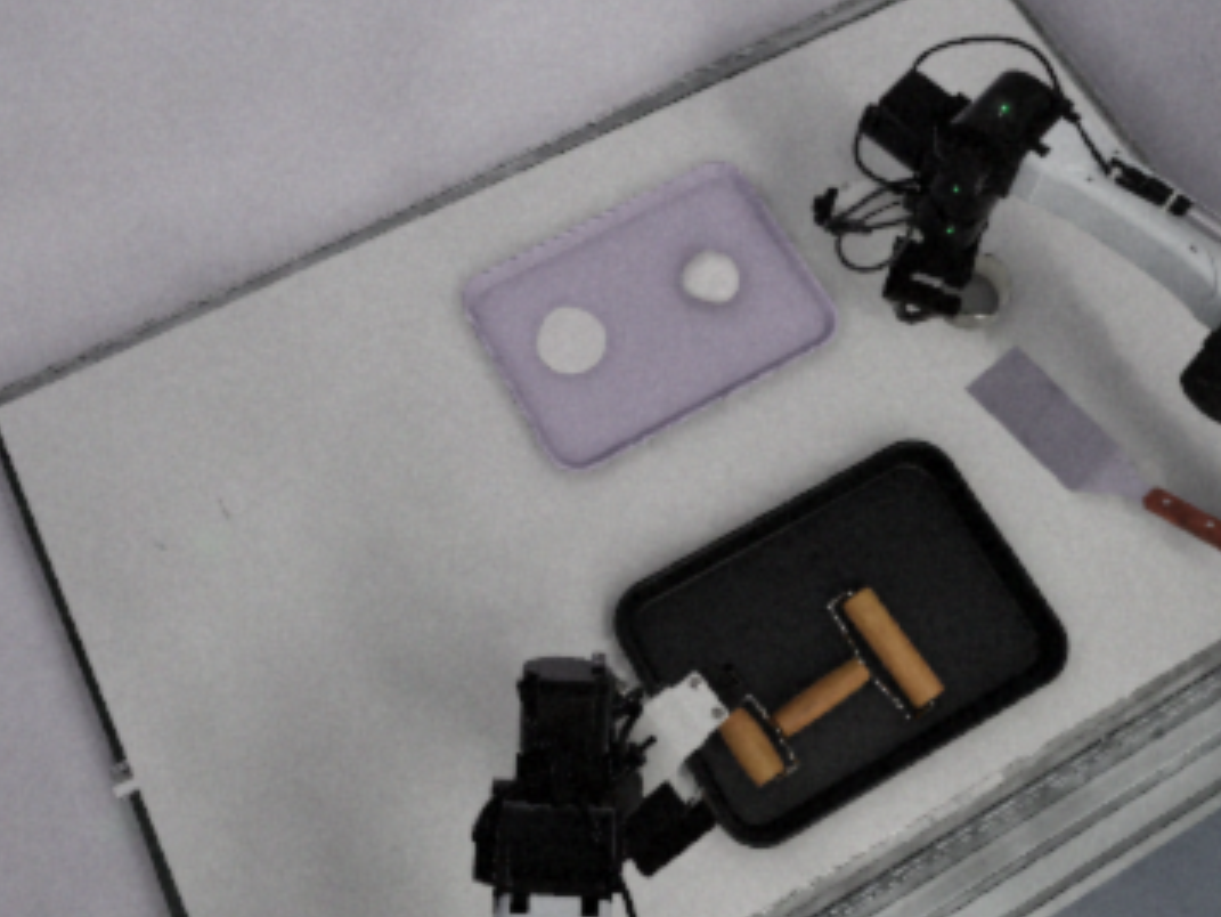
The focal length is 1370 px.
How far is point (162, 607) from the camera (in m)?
1.19
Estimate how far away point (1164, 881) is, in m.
1.14
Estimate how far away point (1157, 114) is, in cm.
139.1
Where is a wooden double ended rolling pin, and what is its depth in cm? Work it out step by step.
Location: (880, 631)
Endpoints: (738, 761), (905, 637)
Apparent size = sqrt((905 - 738)^2 + (761 - 637)^2) = 208 px
True size ≈ 17.8 cm
Depth = focal length * true size / apparent size = 1370 * 17.8 / 208 = 117.2 cm
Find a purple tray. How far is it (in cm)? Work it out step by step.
Location: (709, 210)
Endpoints: (506, 387), (789, 237)
Apparent size = sqrt((789 - 506)^2 + (387 - 237)^2) = 320 px
True size ≈ 31.3 cm
Depth = focal length * true size / apparent size = 1370 * 31.3 / 320 = 134.0 cm
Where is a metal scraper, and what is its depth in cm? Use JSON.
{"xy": [1048, 412], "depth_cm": 127.6}
